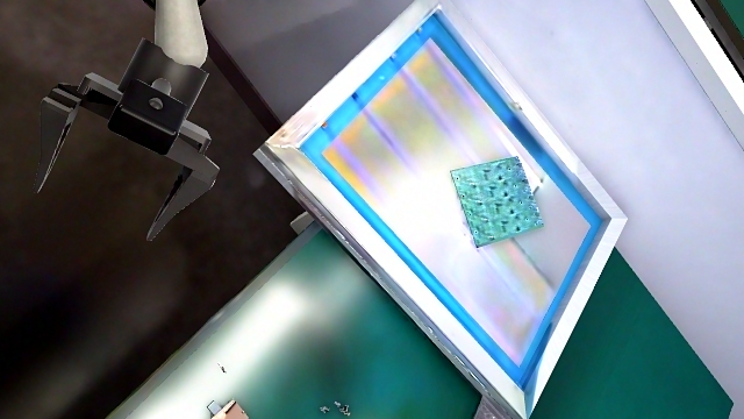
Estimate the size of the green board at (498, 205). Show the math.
Actual size ≈ 11.9 cm
Endpoints: (484, 163), (510, 237)
Apparent size = √((510 − 484)² + (237 − 163)²) = 78 px
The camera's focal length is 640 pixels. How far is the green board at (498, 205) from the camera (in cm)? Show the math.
Distance = focal length × actual size / apparent size = 640 × 11.9 / 78 = 97.6 cm
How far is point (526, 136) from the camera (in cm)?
104.2
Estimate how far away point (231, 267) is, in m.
1.539
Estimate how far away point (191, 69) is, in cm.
49.5
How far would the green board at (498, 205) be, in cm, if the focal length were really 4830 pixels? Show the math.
Distance = focal length × actual size / apparent size = 4830 × 11.9 / 78 = 736.9 cm
